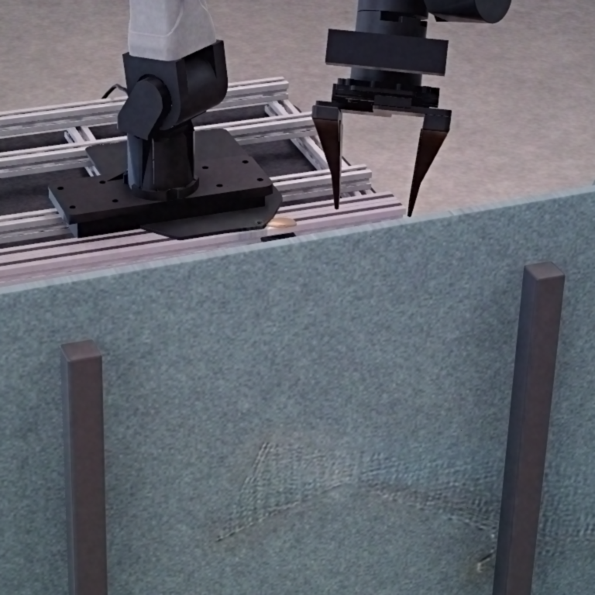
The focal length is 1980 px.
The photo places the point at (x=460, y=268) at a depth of 1.26 meters.
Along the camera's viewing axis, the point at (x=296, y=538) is 1.32 meters out.
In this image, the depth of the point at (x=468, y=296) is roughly 1.27 meters.
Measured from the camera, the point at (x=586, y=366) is 1.34 meters away.
